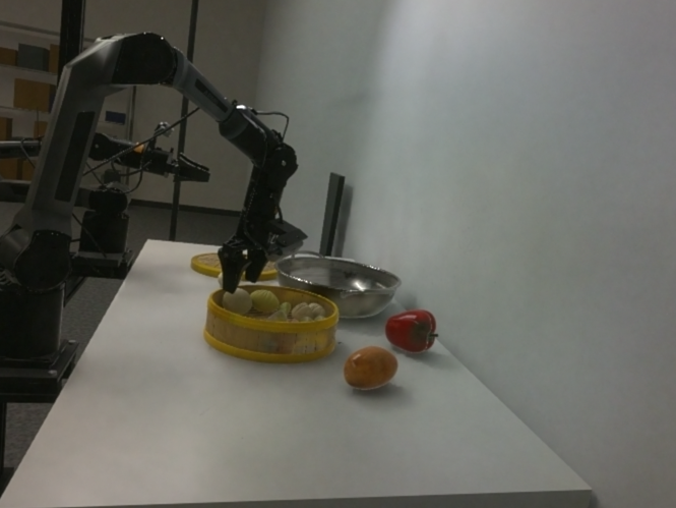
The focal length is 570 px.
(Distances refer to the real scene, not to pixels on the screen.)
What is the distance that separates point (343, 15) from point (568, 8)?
1712 millimetres

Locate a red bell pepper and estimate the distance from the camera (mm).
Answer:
(418, 338), 978 mm

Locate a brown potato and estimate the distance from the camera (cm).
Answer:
[371, 358], 81.3 cm

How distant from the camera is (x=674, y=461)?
54.3 centimetres

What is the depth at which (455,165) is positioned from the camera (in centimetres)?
111.4

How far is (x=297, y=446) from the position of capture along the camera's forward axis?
2.161 ft

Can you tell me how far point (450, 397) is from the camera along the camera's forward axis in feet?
2.77

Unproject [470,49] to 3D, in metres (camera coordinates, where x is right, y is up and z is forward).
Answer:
(0.261, 0.402, 1.099)

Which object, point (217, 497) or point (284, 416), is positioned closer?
point (217, 497)

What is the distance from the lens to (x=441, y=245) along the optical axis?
1.15m

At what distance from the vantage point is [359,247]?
1.75 m

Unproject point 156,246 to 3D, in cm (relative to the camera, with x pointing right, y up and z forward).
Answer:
(-48.4, 1.9, 157.0)

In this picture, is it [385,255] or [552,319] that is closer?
[552,319]

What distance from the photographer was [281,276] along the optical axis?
3.890 feet

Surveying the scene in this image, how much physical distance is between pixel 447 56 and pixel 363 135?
64.9cm

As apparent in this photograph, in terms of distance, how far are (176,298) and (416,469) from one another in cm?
66.3

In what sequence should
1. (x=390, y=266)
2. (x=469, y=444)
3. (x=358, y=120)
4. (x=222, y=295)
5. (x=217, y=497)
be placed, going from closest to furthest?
(x=217, y=497) < (x=469, y=444) < (x=222, y=295) < (x=390, y=266) < (x=358, y=120)

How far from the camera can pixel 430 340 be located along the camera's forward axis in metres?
1.01

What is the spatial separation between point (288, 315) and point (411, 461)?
44.7cm
